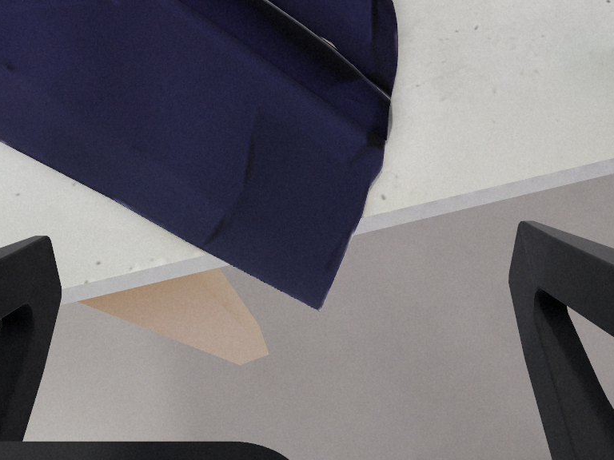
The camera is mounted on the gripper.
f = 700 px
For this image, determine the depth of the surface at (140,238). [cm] approx. 26.7 centimetres
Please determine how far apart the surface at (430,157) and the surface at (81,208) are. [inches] approx. 5.4 inches
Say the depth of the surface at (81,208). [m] approx. 0.270 metres
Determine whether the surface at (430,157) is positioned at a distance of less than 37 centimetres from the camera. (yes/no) yes
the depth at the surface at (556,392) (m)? approx. 0.115 metres
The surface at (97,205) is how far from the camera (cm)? approx. 27.0 centimetres
